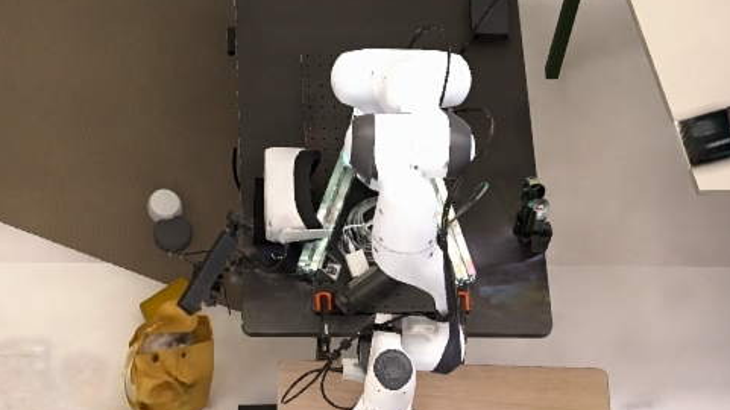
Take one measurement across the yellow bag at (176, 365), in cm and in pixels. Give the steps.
Physical size ≈ 20.7 cm
Edge pixels: (124, 365), (213, 365)
Size in pixels = 213 - 124 = 89 px
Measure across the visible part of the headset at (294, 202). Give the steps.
Physical size ≈ 18.9 cm
Edge pixels: (290, 147), (298, 241)
Size in pixels = √((298 - 290)² + (241 - 147)²) = 94 px
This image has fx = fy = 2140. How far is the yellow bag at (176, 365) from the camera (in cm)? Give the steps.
Depth = focal length · physical size / size in pixels = 2140 · 20.7 / 89 = 497.7 cm
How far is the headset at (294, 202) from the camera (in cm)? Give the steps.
Depth = focal length · physical size / size in pixels = 2140 · 18.9 / 94 = 430.3 cm
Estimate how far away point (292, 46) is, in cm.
452.3
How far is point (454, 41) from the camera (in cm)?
450.8
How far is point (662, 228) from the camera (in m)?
5.034
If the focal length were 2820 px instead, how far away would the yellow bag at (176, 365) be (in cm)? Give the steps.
Depth = focal length · physical size / size in pixels = 2820 · 20.7 / 89 = 655.9 cm
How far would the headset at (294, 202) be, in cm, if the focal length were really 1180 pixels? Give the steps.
Depth = focal length · physical size / size in pixels = 1180 · 18.9 / 94 = 237.3 cm
